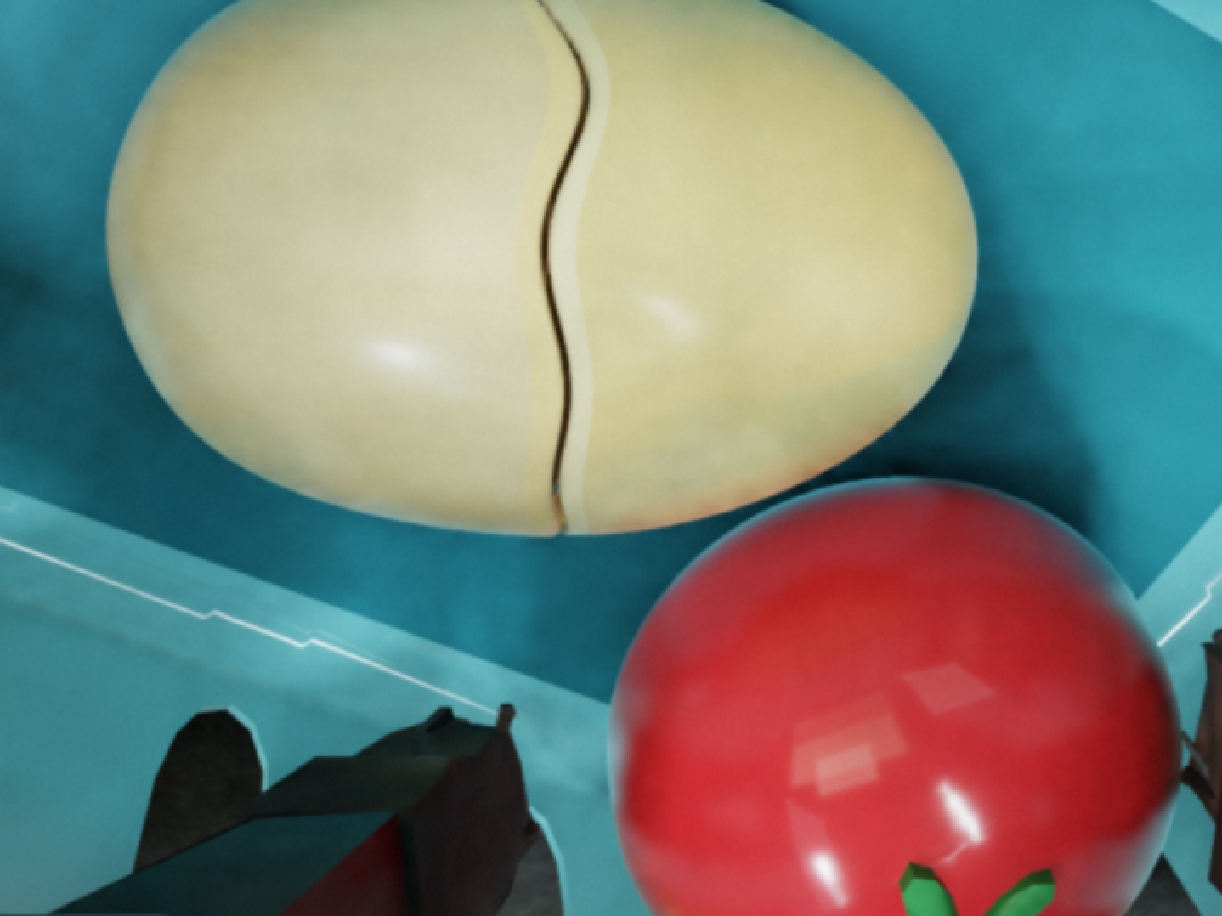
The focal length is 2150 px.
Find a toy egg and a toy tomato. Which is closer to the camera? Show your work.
Toy egg: at (784, 231), depth: about 14.4 cm
Toy tomato: at (891, 838), depth: about 17.1 cm
Comparison: 14.4 < 17.1
Closer to the camera: toy egg
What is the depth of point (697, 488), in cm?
15.1
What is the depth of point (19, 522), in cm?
19.1
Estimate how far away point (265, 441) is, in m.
0.147
